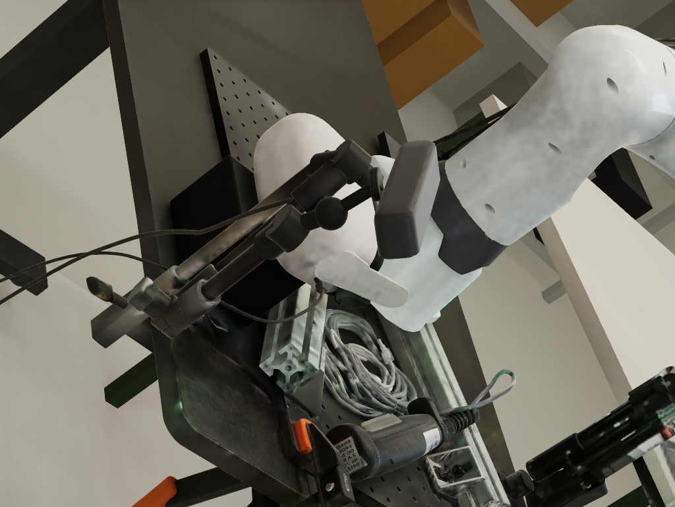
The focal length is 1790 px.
Relative to the camera, the black cylinder @ x=389, y=449 sits at a depth of 5.5 feet.
Point x=13, y=490 lies at roughly 8.5 feet from the camera.
The Euclidean distance from point x=399, y=473 to the black cylinder @ x=389, y=449 measures 0.3 feet.
Seen from the camera, of point x=111, y=364 and point x=359, y=342 the further one is point x=111, y=364.
Going straight from point x=209, y=474 to point x=323, y=499 covers 0.5 feet.
Comparing point x=202, y=37 and point x=209, y=474, the smaller distance from the camera belongs to point x=209, y=474.
Point x=13, y=490 and point x=202, y=37 sit about 2.8 feet from each other.
